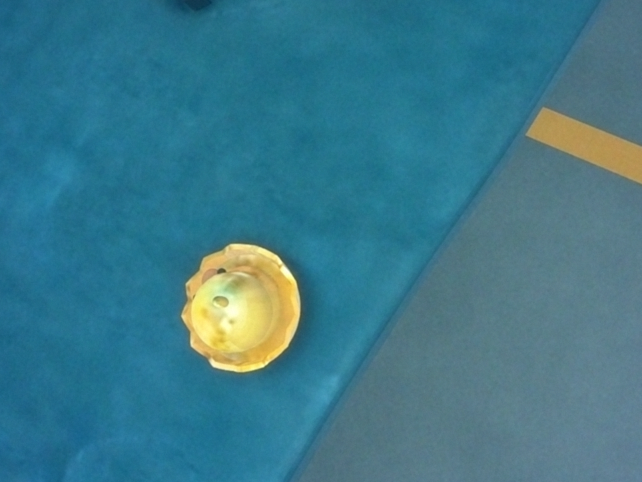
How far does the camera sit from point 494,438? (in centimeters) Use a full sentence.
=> In camera coordinates, point 494,438 has a depth of 89.1 centimeters.
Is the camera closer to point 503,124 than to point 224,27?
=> yep
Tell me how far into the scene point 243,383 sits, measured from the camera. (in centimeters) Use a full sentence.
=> The distance between the lens and point 243,383 is 23.8 centimeters.
